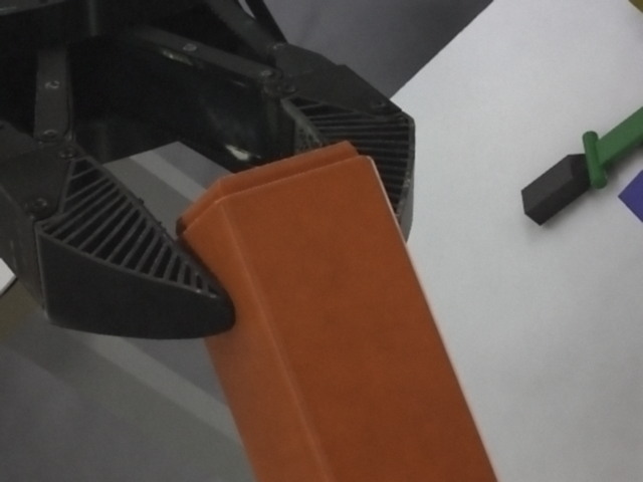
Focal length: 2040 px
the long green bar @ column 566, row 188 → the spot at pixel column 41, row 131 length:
11.2 inches
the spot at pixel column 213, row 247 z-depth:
18.4 inches
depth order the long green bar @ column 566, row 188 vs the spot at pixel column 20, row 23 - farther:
The long green bar @ column 566, row 188
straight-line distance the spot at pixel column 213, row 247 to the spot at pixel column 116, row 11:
4.6 inches
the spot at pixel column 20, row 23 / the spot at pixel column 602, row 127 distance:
11.5 inches
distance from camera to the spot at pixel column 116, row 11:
22.1 inches
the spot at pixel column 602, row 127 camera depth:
30.4 inches
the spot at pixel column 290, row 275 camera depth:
18.1 inches
